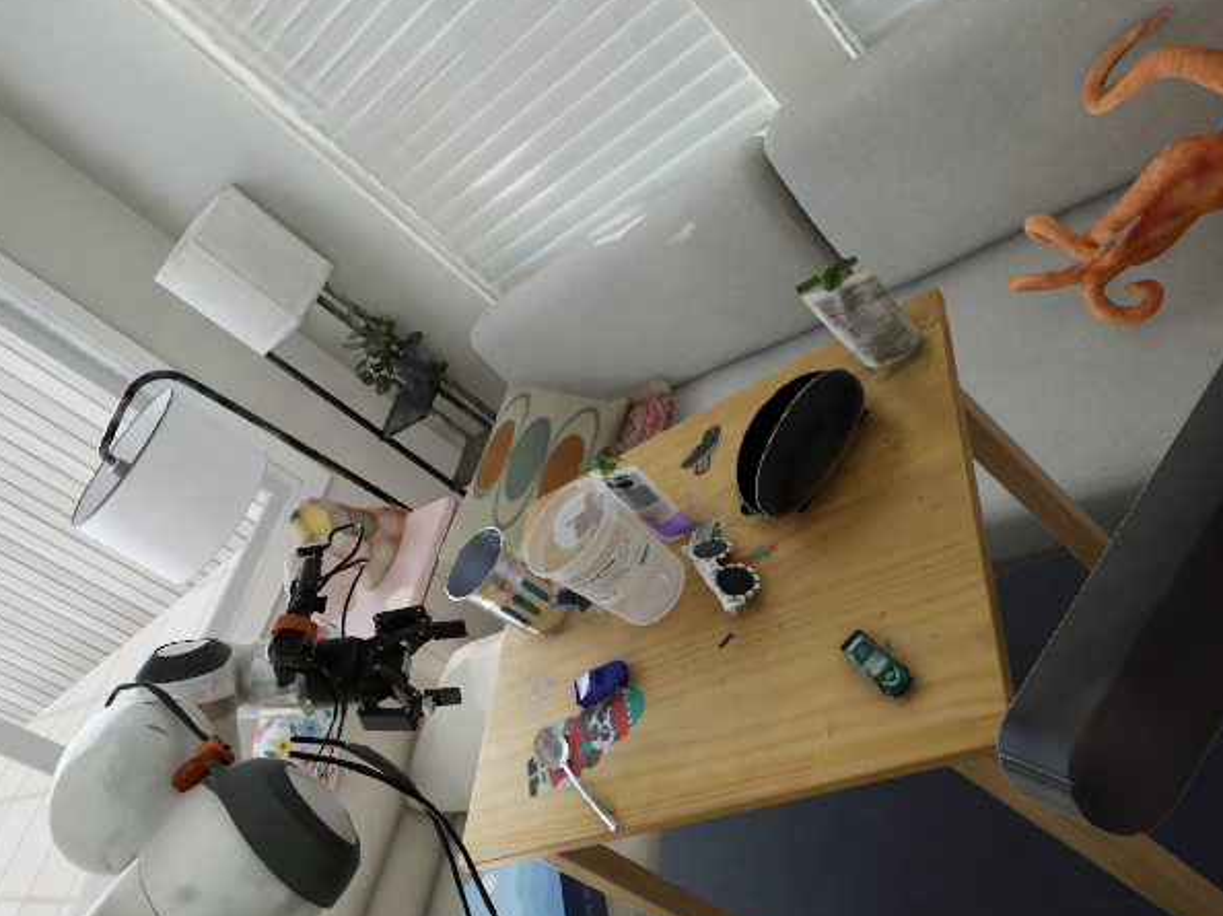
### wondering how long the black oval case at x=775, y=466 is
Approximately 17 centimetres

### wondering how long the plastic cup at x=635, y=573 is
Approximately 17 centimetres

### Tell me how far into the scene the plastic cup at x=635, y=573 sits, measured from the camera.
Approximately 101 centimetres

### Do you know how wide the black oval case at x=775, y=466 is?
Approximately 10 centimetres

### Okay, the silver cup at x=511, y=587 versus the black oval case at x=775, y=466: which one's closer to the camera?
The black oval case

